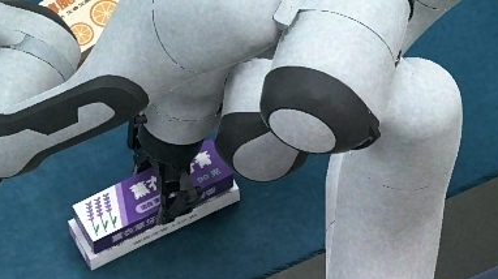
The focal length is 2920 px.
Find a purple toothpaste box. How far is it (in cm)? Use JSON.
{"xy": [132, 202], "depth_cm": 339.3}
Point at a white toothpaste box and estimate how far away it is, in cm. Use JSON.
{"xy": [112, 254], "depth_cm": 341.9}
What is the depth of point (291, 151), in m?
3.130
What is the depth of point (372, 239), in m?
2.931
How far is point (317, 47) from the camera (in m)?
2.716
